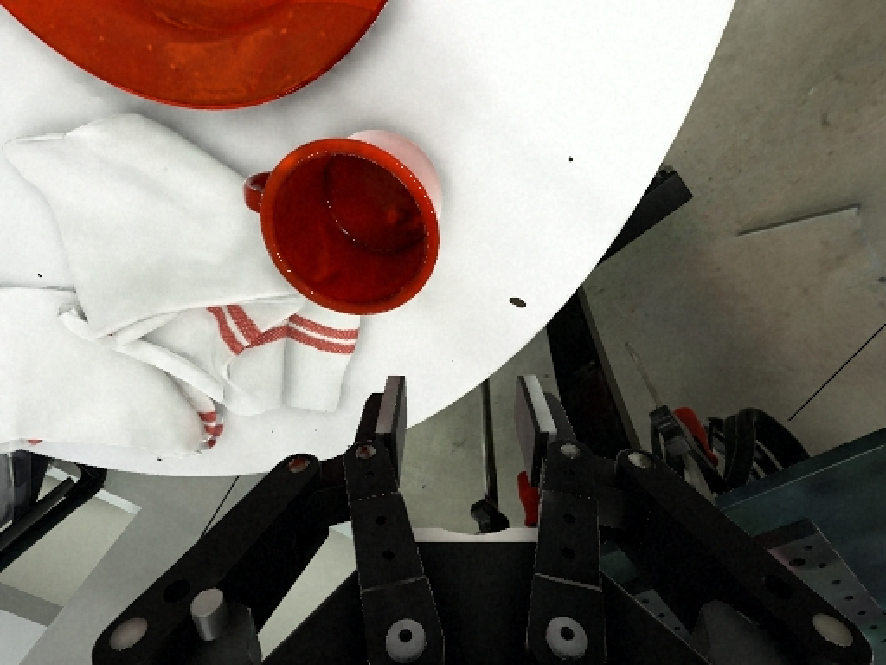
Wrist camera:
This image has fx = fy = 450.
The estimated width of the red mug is 10.7 cm.
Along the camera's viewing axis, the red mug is 30.4 cm out.
